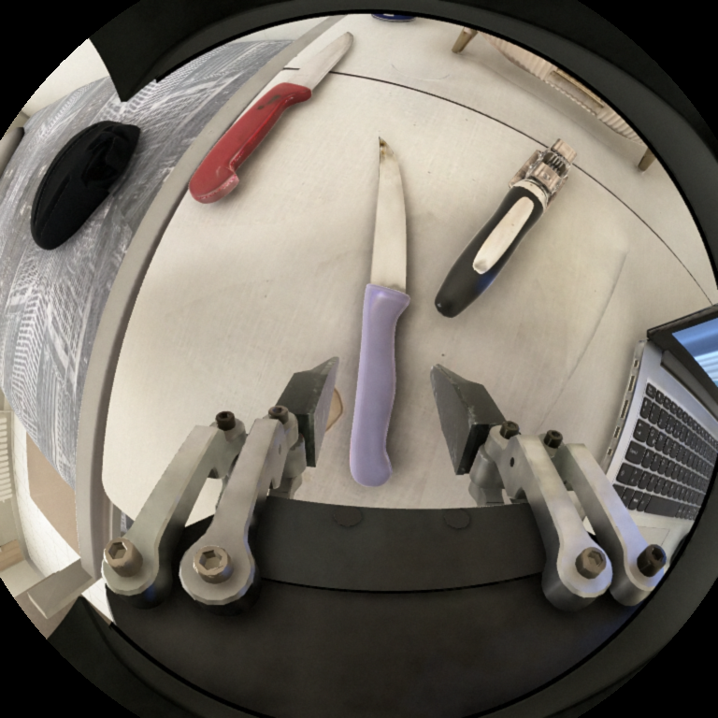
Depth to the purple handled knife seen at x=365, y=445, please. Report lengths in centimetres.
15.2 centimetres

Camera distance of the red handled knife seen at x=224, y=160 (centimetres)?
15.5 centimetres

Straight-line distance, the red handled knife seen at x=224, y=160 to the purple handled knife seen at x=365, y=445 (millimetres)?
211 millimetres

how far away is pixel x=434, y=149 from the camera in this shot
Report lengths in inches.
6.7 inches

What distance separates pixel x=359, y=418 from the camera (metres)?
0.154 metres

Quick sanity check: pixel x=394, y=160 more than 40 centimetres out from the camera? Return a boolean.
False

